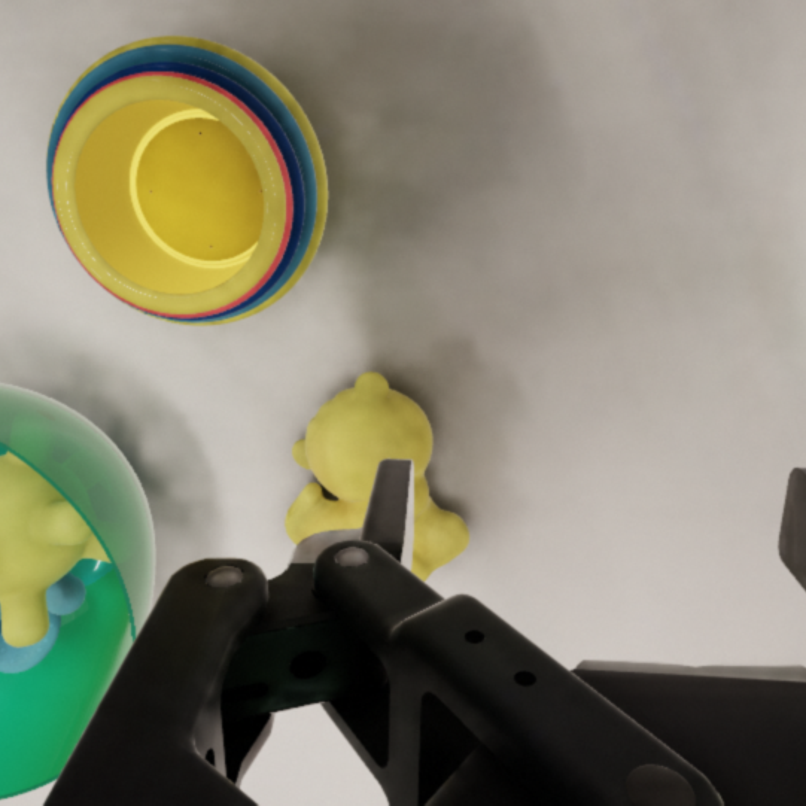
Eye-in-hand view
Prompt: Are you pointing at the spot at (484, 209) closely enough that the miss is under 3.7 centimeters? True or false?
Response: false

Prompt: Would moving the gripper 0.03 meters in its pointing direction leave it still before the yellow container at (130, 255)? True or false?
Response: true

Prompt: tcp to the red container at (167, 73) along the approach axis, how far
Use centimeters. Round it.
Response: about 6 centimeters

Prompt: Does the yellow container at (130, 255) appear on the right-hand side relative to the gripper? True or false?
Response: false

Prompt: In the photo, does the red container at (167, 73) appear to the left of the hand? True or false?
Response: true

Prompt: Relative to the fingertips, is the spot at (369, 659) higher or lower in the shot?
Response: lower

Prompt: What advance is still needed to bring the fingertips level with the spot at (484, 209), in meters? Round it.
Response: about 0.12 meters

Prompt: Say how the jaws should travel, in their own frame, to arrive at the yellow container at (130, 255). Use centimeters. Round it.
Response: 13 centimeters to the left, 4 centimeters up, 8 centimeters forward

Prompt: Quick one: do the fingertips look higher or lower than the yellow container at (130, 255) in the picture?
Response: lower

